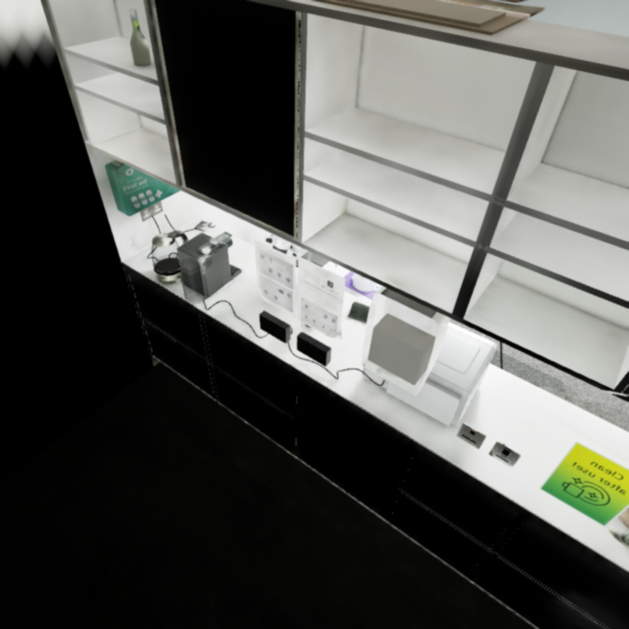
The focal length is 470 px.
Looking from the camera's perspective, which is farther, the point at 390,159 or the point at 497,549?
the point at 497,549

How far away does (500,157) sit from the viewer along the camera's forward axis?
4.124 feet

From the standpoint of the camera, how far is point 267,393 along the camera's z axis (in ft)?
7.832

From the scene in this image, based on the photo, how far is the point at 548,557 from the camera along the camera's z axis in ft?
5.681

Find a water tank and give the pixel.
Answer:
(189, 288)

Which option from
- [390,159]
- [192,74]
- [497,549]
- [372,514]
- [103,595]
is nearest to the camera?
[390,159]

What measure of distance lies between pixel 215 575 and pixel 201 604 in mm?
135

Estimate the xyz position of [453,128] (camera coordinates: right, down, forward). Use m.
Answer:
(0.402, -0.540, 1.350)

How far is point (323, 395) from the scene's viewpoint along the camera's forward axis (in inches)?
81.35

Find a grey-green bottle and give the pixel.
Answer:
(139, 56)

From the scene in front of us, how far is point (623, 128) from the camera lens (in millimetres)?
1107

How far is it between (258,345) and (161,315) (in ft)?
2.592

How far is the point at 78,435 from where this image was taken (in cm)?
279.9

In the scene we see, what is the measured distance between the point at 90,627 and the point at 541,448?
211.6cm

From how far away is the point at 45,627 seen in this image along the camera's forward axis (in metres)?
2.095

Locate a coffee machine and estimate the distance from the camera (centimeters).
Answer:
(216, 256), 229.6 centimeters

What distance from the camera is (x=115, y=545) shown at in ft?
7.739

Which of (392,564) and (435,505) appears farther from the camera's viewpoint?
(392,564)

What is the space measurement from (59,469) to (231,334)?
1348 mm

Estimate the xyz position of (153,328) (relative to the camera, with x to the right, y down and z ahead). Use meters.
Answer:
(-0.978, 0.087, 2.835)
